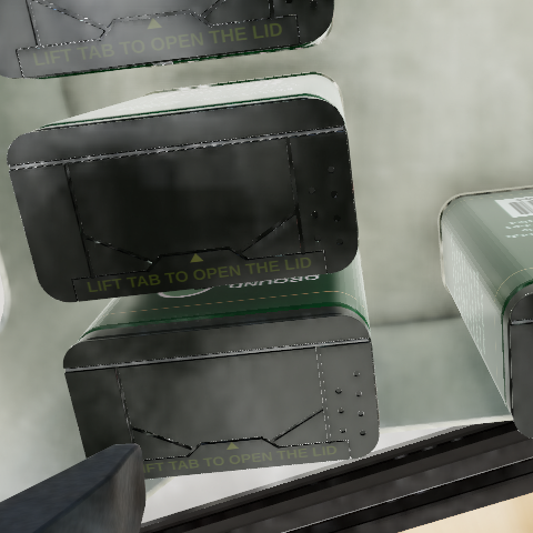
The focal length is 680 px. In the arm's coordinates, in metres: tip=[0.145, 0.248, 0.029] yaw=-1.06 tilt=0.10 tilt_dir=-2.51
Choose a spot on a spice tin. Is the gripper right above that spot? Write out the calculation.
Spice tin: pixel (283, 148)
Spot straight below the gripper: (366, 269)
Offset right in the image ≈ -0.017 m
Offset up in the image ≈ 0.049 m
Image right, in the arm's axes = (cos(yaw), sin(yaw)) = (cos(-1.06), sin(-1.06)) = (0.489, -0.872)
Image up, in the arm's axes = (-sin(yaw), cos(yaw)) = (0.872, 0.489)
Move = offset right × image right + offset up × image up = -0.017 × (0.489, -0.872) + 0.049 × (0.872, 0.489) = (0.034, 0.039) m
Goal = tip + move = (0.145, 0.248) + (0.034, 0.039) = (0.179, 0.287) m
Length of the move = √(0.034² + 0.039²) = 0.052 m
Lined up (within 0.02 m)? 0.052 ≥ 0.02, so no
